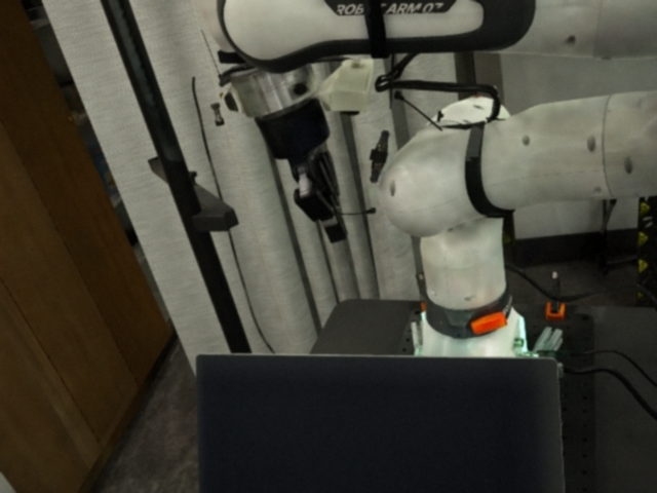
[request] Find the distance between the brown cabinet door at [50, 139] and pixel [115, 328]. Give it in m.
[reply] around 0.74 m
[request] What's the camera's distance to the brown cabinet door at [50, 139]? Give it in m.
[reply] around 2.09 m
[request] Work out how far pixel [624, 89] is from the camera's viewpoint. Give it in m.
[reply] around 2.26 m
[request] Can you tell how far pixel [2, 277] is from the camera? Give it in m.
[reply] around 1.83 m
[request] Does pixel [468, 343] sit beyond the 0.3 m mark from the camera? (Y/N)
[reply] Y
